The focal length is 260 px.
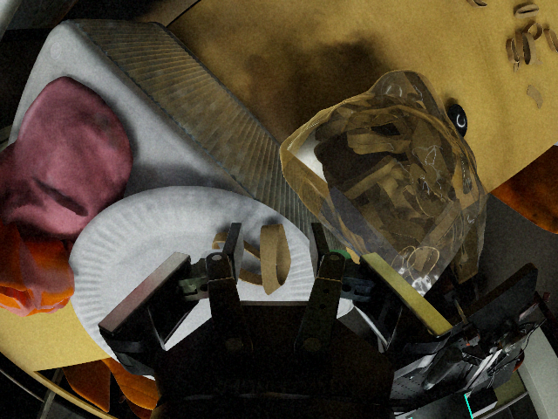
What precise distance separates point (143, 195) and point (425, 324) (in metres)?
0.163

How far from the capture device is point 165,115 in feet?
0.479

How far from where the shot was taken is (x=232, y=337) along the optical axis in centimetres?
7.8

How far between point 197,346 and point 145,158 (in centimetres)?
12.7

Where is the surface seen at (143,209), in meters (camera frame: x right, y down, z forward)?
(-0.088, 0.000, 0.153)

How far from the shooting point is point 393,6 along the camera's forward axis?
222 millimetres

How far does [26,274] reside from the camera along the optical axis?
0.110 metres

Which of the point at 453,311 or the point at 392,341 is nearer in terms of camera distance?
the point at 392,341

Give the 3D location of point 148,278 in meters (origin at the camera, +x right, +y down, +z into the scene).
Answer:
(-0.060, 0.032, 0.107)

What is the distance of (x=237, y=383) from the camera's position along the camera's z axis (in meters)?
0.068

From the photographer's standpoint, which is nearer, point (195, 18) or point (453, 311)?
point (195, 18)

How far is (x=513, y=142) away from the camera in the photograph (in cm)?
30.1

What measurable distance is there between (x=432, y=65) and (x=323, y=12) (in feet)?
0.500

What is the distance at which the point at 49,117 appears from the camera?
122mm

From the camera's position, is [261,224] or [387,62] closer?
[261,224]

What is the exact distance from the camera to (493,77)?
25.2 cm

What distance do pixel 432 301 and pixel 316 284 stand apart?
2.034m
